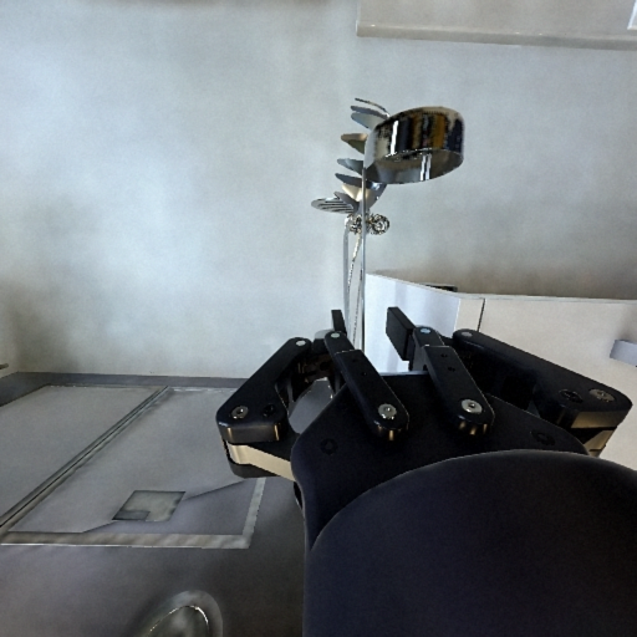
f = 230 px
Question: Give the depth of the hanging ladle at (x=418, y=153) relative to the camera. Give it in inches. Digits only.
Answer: 6.2

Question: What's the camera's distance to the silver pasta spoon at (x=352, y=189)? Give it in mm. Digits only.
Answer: 203

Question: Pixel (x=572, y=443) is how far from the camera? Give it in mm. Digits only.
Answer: 63

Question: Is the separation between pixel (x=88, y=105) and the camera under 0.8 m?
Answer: yes

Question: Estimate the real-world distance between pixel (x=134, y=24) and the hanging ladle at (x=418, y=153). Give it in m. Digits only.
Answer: 0.590

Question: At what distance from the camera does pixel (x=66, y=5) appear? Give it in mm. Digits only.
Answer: 383

